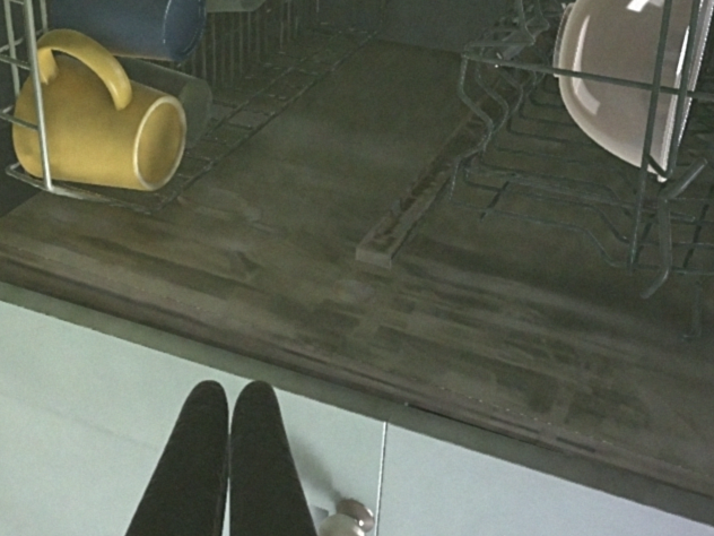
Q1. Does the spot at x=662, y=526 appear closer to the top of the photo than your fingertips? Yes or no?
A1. No

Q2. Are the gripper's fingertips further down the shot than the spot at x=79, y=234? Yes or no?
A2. Yes

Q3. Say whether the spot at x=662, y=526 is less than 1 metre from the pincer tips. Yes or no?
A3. Yes

